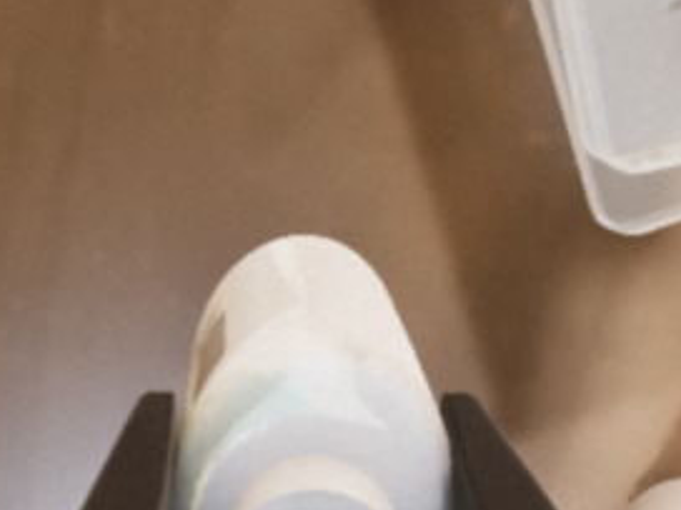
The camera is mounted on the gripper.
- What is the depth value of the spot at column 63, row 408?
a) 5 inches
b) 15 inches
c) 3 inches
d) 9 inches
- d
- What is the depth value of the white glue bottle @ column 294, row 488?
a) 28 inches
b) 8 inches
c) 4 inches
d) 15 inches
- c
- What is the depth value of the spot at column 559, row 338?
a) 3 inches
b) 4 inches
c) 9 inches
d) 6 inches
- c
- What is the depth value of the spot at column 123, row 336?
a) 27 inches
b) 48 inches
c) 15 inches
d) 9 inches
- d
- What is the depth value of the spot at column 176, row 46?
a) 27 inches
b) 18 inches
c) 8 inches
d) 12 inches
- c
